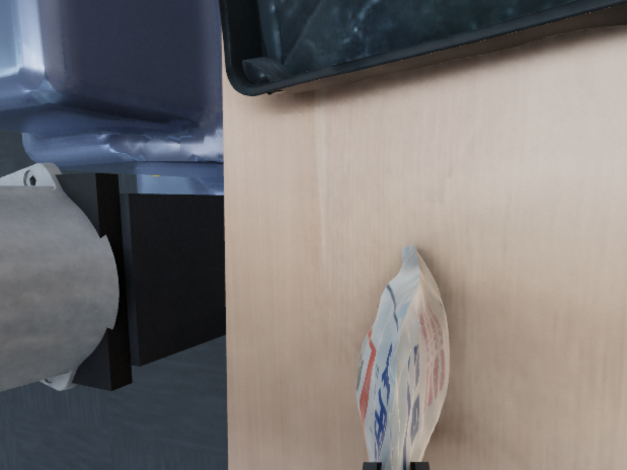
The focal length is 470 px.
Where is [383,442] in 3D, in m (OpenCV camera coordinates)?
(0.028, 0.081, 0.178)

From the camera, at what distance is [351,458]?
30.4cm

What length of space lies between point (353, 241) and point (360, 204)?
0.078 ft

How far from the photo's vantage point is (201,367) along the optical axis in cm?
138.0

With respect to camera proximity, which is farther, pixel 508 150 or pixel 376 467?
pixel 508 150

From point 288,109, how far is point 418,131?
91 mm

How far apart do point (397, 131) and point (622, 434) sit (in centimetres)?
20.5

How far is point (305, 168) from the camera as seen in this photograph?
30.7 cm

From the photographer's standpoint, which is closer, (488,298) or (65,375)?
(488,298)

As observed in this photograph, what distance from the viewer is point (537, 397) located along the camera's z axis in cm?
23.8

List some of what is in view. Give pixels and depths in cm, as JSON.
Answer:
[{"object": "white food packet", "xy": [409, 308], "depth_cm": 16.4}]

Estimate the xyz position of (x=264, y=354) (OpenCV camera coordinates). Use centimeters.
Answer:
(-3.2, 8.4, 33.5)

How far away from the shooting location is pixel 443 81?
0.256 metres

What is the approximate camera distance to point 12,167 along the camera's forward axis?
175.4 cm

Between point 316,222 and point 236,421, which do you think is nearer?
point 316,222

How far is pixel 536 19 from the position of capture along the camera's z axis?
199 mm

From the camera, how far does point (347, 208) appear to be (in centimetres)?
29.3

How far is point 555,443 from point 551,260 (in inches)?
3.97
